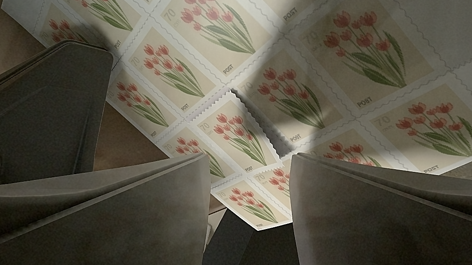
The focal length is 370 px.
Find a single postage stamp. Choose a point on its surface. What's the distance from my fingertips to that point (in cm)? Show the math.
Where the fingertips would meet: pixel (249, 167), depth ≈ 9.4 cm
Single postage stamp: pixel (255, 153), depth ≈ 10.7 cm
Ahead = object depth - fingertip depth = 10.7 - 9.4 = 1.3 cm
Right of the fingertips ≈ 0.2 cm
Down from the fingertips ≈ -0.3 cm
Straight-line distance = √(ahead² + right² + down²) = √(1.3² + 0.2² + (-0.3)²) = 1.3 cm
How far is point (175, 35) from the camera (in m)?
0.091
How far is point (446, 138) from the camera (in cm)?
8.3
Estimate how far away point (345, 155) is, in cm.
9.5
